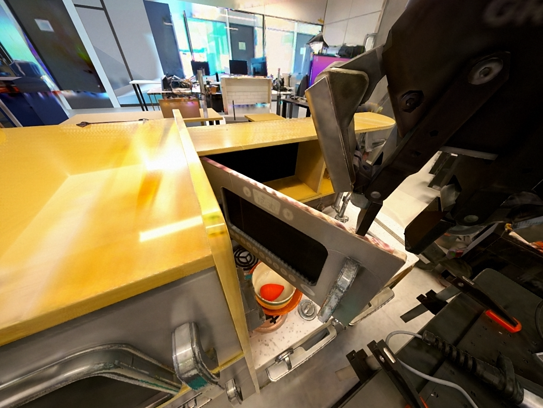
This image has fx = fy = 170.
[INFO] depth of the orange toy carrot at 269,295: 46.3cm
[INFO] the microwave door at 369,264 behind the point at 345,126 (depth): 8.2cm
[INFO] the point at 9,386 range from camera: 9.0cm
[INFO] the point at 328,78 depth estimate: 6.9cm
